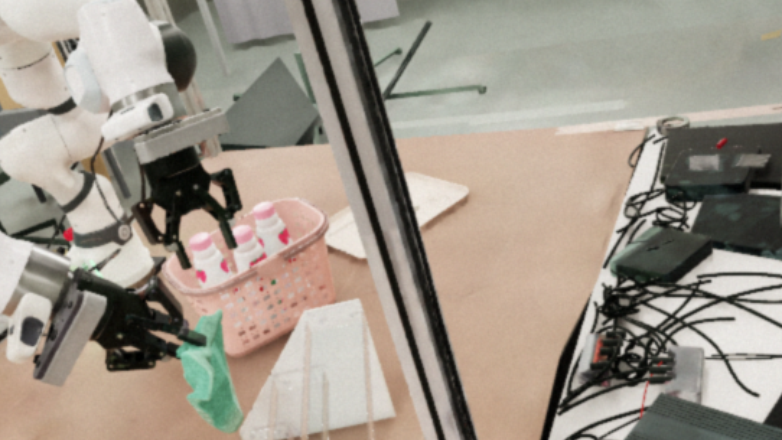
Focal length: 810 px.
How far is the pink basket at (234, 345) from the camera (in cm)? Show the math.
Actual size: about 26.0 cm
Opposite edges: (196, 312), (324, 239)
Size in pixels = sqrt((324 - 196)^2 + (312 - 239)^2) = 147 px
Distance from the camera = focal length * actual size / size in pixels = 810 * 26.0 / 147 = 143.3 cm
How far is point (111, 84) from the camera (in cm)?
101.7
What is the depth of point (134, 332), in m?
0.97
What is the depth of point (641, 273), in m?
1.29
